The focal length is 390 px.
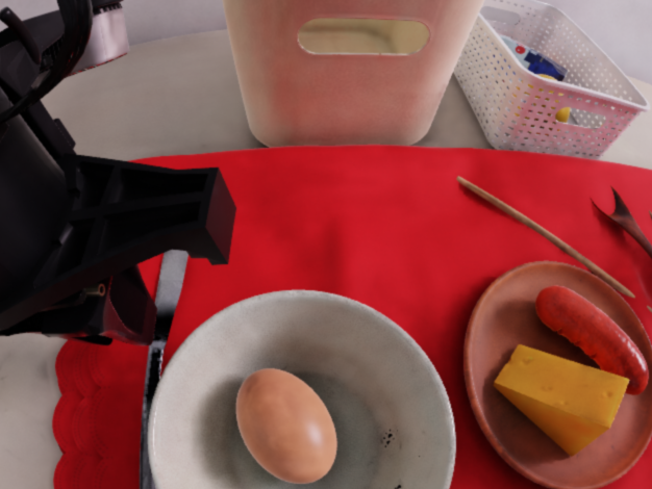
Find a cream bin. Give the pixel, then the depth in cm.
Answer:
(290, 37), 20.7 cm

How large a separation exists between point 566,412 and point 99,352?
258 millimetres

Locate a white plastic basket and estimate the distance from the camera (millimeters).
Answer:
[501,127], 293 millimeters

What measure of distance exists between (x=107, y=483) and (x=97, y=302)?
128 millimetres

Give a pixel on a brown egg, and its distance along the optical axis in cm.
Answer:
[279, 410], 14.7 cm

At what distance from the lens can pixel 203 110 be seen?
1.093 feet

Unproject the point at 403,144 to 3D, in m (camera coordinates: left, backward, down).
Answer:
(-0.059, -0.297, -0.080)

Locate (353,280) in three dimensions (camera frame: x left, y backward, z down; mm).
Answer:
(-16, -227, 21)

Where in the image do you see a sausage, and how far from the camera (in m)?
(622, 353), 0.173 m

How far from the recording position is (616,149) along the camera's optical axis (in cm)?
34.1

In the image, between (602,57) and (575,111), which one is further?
(575,111)

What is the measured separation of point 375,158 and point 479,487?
22.1 centimetres

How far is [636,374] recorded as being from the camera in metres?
0.167

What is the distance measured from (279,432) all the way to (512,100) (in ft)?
0.920

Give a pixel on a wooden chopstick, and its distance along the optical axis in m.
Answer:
[566,248], 0.246 m

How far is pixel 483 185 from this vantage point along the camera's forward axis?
0.280m

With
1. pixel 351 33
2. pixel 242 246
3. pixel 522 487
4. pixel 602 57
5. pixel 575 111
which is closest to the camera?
pixel 522 487

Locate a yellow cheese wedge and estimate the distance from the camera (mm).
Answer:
(586, 399), 150 mm

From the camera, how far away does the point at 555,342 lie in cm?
20.4

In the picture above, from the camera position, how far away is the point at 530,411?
0.568ft

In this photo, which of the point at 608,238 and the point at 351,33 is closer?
the point at 608,238

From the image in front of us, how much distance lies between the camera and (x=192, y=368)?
0.162m

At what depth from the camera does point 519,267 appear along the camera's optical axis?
0.730ft
